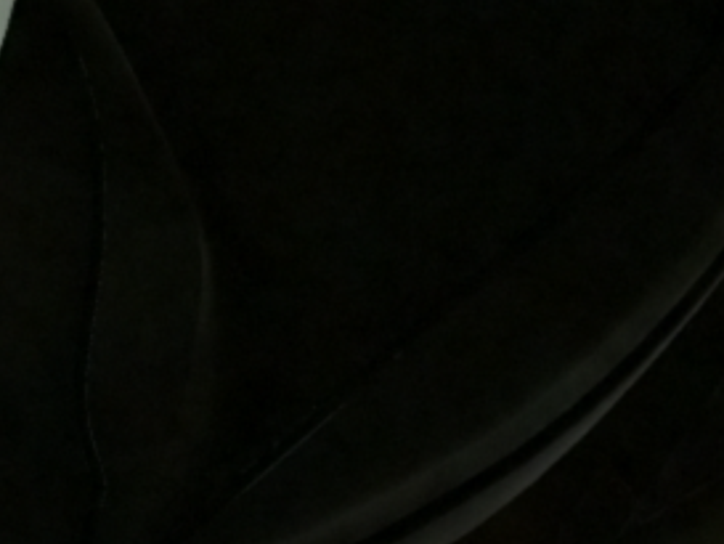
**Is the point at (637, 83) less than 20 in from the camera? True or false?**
false

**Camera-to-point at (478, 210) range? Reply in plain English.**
The estimated depth of the point at (478, 210) from the camera is 24.9 in.

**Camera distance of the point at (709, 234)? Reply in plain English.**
The picture puts the point at (709, 234) at a depth of 25.9 in.

